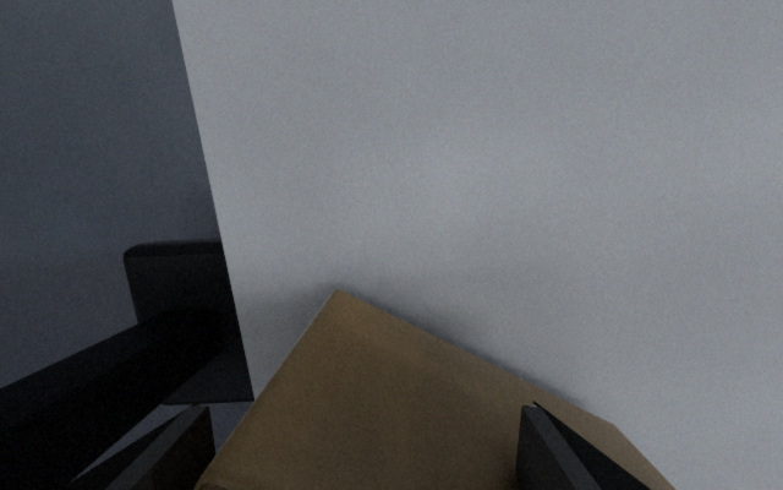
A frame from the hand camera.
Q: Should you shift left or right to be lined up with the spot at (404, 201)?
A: Right.
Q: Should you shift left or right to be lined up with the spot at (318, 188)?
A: Left.
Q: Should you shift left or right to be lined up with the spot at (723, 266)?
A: Right.
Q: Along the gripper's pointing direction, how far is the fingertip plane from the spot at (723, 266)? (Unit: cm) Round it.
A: 7cm.
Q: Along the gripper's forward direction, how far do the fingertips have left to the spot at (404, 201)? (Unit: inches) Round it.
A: 3in.
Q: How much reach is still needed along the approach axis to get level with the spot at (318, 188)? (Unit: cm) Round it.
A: 7cm.
